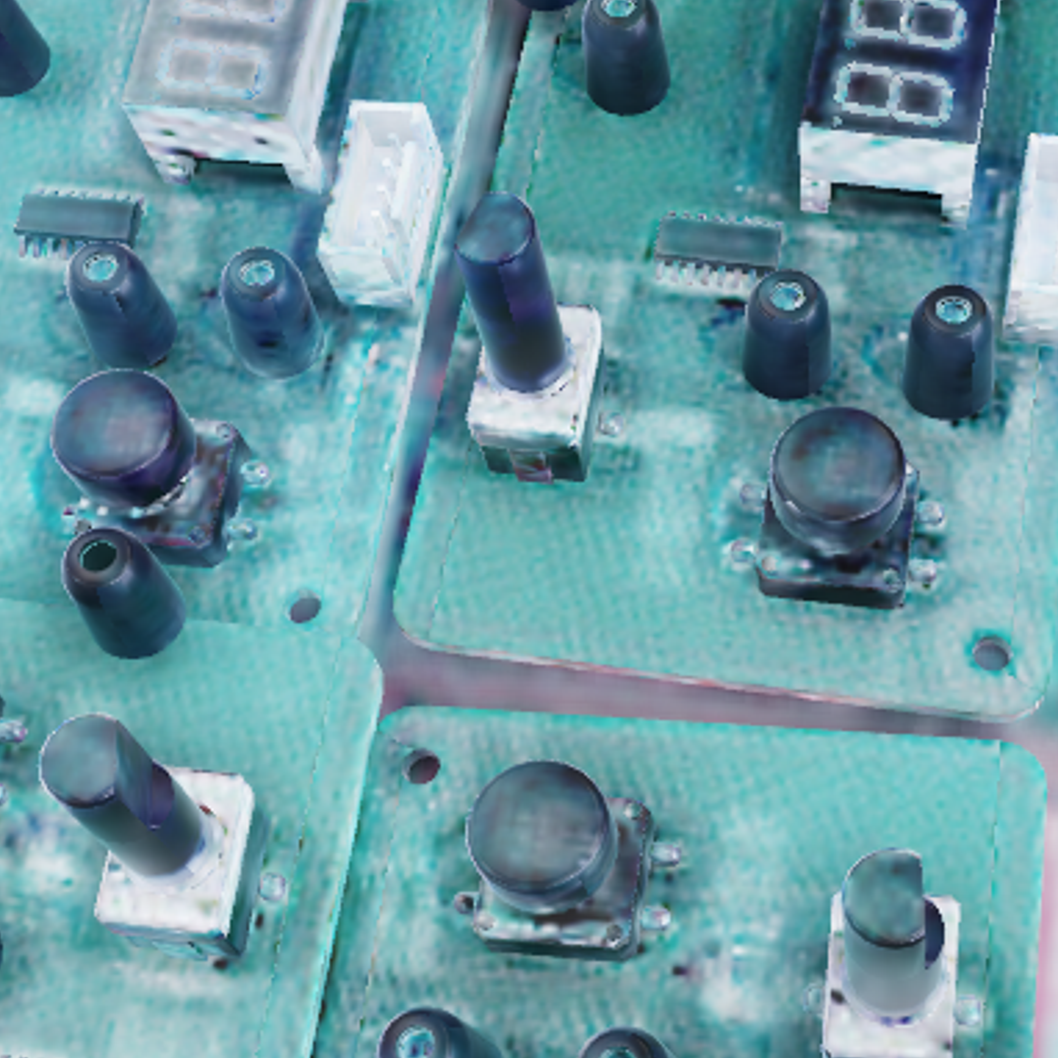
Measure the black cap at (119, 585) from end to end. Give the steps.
Physical size ≈ 1.1 cm
Edge pixels: (88, 529), (157, 653)
Size in the image = √((157 − 88)² + (653 − 529)²) = 142 px
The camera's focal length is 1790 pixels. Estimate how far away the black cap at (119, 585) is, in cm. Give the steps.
Depth = focal length × physical size / size in the image = 1790 × 1.1 / 142 = 13.9 cm
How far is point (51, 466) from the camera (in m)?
0.145
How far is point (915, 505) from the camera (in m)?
0.137
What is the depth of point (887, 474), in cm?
12.7
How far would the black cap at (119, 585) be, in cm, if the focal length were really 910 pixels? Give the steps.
Depth = focal length × physical size / size in the image = 910 × 1.1 / 142 = 7.0 cm
